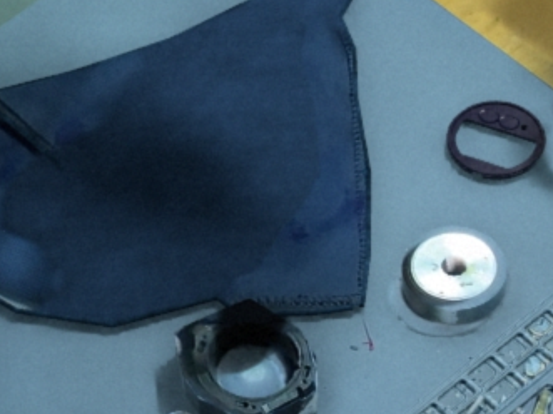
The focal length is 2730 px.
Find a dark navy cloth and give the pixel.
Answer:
[159, 129]

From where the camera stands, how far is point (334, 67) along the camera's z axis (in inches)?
38.18

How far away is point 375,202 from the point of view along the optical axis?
36.83 inches

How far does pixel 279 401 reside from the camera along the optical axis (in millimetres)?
871

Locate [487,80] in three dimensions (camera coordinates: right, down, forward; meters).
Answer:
(0.074, -0.045, 0.968)

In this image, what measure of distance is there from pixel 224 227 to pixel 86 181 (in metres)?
0.053

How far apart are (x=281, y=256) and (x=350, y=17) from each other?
0.114 m

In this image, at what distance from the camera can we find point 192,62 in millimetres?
973

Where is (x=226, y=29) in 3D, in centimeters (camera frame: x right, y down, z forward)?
(-1.8, -6.4, 98.3)

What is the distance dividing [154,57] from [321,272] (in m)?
0.114

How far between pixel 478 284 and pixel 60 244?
142mm

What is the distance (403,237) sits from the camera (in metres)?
0.925

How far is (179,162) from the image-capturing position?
94.5cm

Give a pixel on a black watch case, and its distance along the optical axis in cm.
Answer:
(241, 381), 88.5 cm

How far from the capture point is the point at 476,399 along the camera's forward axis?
87.9 centimetres

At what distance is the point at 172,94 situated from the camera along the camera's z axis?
96.4 centimetres
